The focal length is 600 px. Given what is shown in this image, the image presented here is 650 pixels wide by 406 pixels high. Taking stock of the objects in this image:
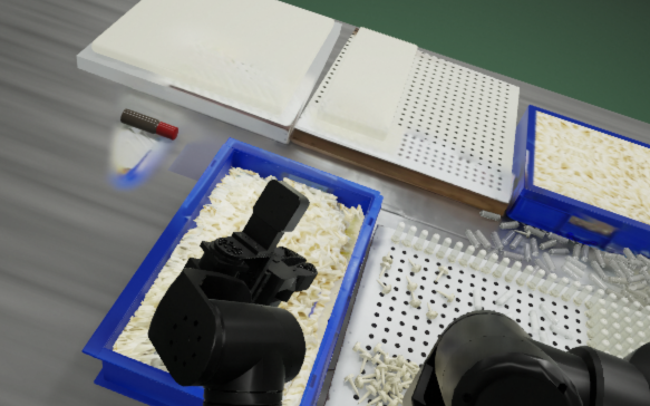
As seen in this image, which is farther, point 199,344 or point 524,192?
point 524,192

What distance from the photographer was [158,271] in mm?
1047

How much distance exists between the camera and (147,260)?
1.03 metres

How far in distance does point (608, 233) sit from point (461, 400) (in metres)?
1.14

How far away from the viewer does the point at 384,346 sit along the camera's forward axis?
42.27 inches

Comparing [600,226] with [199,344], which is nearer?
[199,344]

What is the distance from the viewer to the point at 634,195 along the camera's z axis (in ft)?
4.72

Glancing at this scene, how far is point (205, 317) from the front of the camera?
1.712 ft

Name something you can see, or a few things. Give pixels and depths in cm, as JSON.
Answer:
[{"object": "red tipped dark cylinder", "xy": [129, 115], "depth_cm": 137.7}, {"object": "blue crate", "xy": [172, 400], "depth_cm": 95.1}]

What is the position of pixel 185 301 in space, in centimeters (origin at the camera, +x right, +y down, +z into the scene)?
(-12.6, 8.9, 54.2)

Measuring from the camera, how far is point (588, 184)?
4.694 feet

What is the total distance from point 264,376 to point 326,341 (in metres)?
0.46

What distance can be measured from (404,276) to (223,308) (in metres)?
0.70

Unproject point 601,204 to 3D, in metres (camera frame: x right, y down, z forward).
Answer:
(0.635, 0.004, 1.389)

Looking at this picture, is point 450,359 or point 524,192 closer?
point 450,359

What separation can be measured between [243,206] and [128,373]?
392 mm

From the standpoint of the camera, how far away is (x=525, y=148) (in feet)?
4.87

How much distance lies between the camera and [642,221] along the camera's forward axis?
1377 mm
